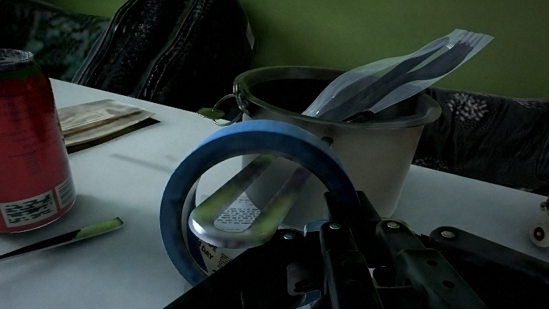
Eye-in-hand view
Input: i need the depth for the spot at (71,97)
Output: 49.4 centimeters.
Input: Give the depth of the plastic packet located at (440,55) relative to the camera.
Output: 28.3 centimeters.
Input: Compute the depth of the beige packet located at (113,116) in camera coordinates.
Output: 41.1 centimeters.
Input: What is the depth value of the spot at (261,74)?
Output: 31.5 centimeters.
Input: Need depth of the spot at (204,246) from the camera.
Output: 17.0 centimeters.
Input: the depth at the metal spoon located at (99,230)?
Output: 24.0 centimeters.
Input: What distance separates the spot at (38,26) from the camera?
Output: 108.5 centimeters.
